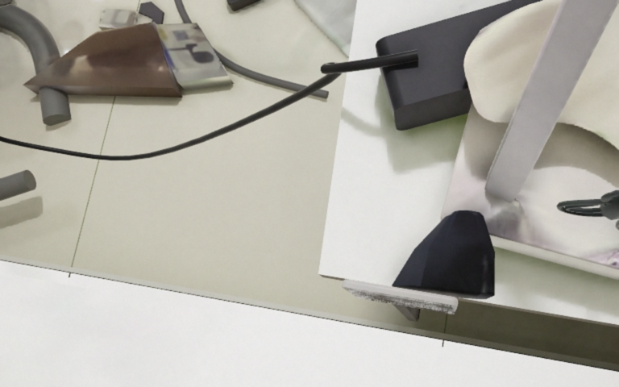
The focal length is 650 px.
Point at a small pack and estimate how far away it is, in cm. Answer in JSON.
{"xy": [181, 56], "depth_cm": 125.6}
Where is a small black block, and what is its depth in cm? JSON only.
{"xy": [454, 244], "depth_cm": 31.5}
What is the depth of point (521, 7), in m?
0.341
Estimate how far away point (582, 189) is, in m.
0.338
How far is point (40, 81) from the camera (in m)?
1.290
